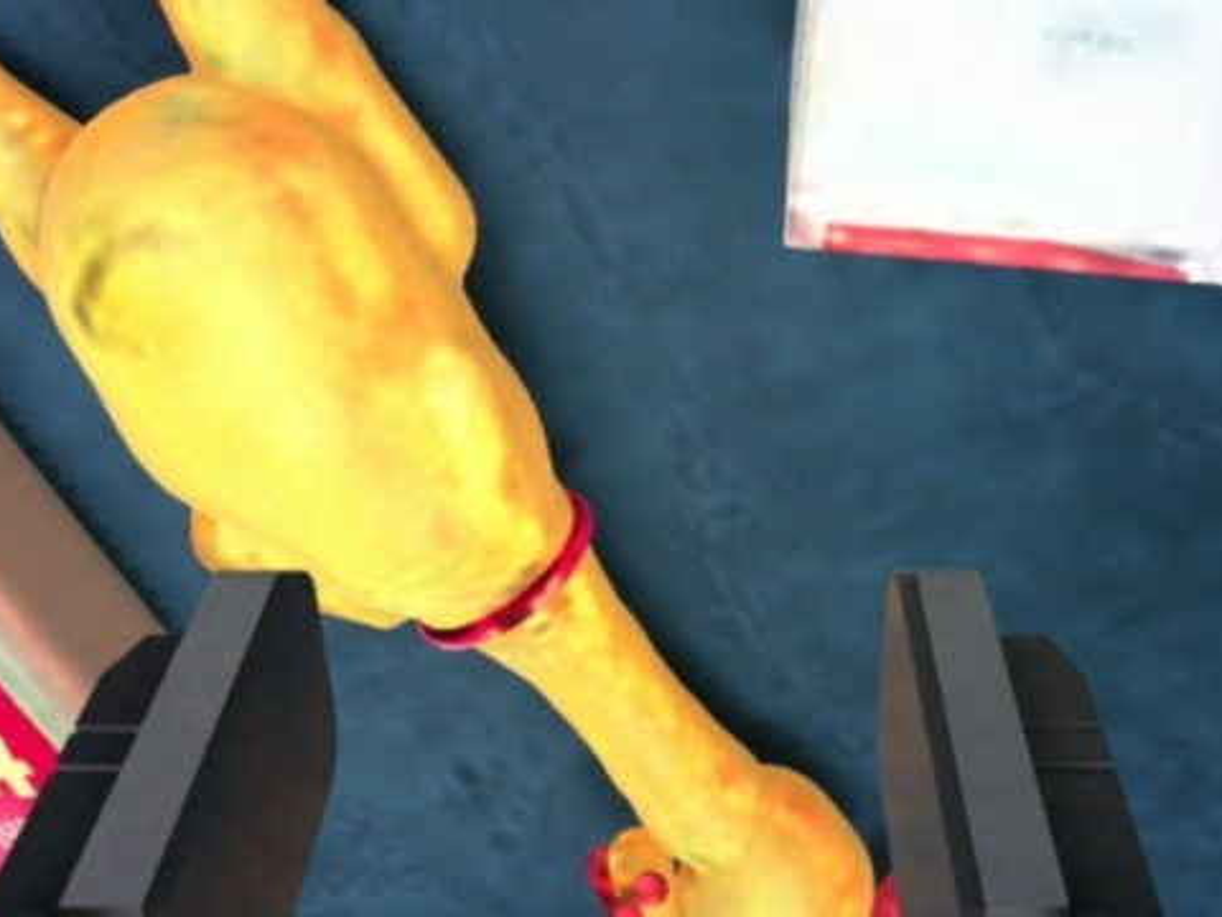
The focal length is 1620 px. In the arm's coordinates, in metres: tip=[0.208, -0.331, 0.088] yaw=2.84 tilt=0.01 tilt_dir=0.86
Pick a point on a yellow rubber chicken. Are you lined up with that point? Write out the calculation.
Yellow rubber chicken: at (202, 217)
Spot straight below the gripper: (663, 1)
Offset right in the image ~ -0.071 m
Offset up in the image ~ -0.017 m
Image right, in the arm's axes = (cos(yaw), sin(yaw)) = (cos(2.84), sin(2.84)) = (-0.955, 0.297)
Image up, in the arm's axes = (-sin(yaw), cos(yaw)) = (-0.297, -0.955)
Move = offset right * image right + offset up * image up = -0.071 * (-0.955, 0.297) + (-0.017) * (-0.297, -0.955) = (0.073, -0.005) m
Target = tip + move = (0.208, -0.331) + (0.073, -0.005) = (0.281, -0.336) m
Distance to move = sqrt(0.073**2 + (-0.005)**2) = 0.073 m
Lined up (within 0.02 m)? 0.073 >= 0.02, so no
